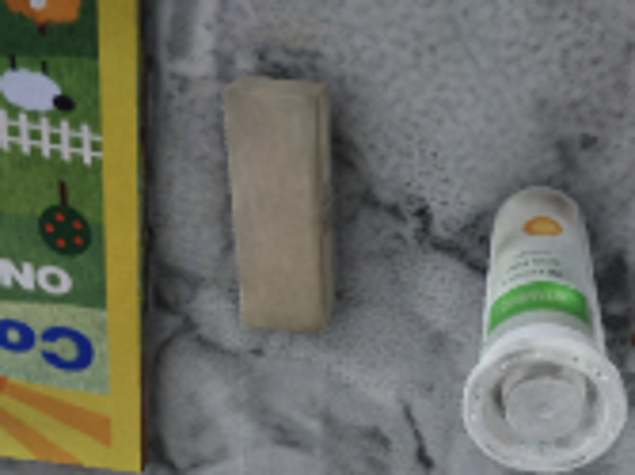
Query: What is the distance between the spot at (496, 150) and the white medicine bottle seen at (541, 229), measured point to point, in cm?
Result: approx 3 cm
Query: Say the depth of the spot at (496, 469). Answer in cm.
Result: The spot at (496, 469) sits about 27 cm away.
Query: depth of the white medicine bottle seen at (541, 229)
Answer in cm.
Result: Estimated at 19 cm.
